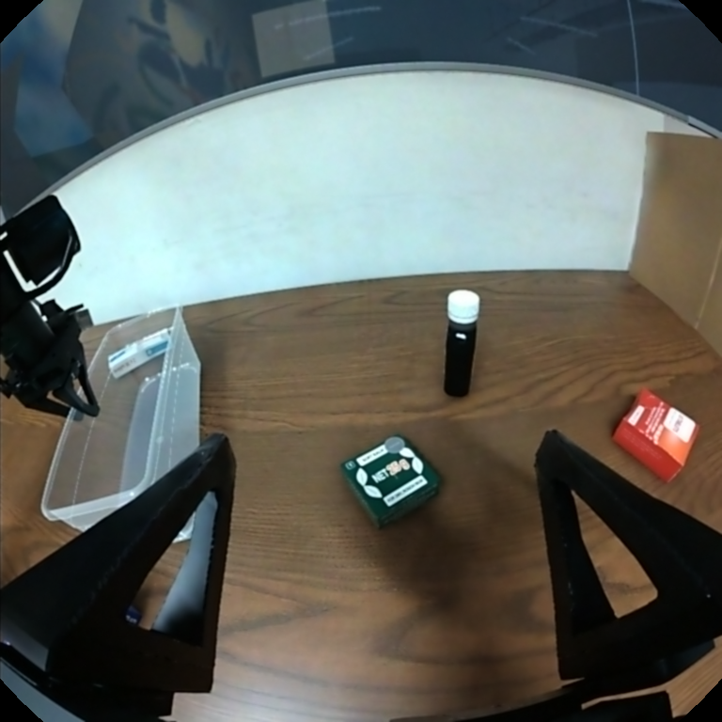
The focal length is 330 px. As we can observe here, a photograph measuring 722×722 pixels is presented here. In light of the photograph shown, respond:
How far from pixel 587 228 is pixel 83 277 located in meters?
1.13

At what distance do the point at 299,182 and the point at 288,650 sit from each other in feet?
2.00

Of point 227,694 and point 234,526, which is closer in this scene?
point 227,694

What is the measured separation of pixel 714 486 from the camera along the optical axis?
0.19 metres

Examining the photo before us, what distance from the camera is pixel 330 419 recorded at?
353mm

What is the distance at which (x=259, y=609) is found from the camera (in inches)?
7.89

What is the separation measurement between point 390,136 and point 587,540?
582 millimetres

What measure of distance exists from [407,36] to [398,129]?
183 millimetres

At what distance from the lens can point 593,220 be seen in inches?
19.84

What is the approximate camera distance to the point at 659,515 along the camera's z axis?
43 millimetres

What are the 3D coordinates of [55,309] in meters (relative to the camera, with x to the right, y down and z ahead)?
(-0.363, -0.061, 0.273)

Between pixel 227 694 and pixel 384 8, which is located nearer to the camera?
pixel 227 694

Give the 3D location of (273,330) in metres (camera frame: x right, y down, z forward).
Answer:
(-0.139, -0.048, 0.511)

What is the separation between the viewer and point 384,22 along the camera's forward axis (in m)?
0.34

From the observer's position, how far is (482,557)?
0.22 m

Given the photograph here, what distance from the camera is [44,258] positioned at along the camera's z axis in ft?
0.61

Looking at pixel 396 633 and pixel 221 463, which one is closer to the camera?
pixel 221 463

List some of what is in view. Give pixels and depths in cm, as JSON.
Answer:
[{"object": "dark bottle", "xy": [462, 369], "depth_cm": 32.3}, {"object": "dark green small box", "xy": [395, 477], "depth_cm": 26.0}]
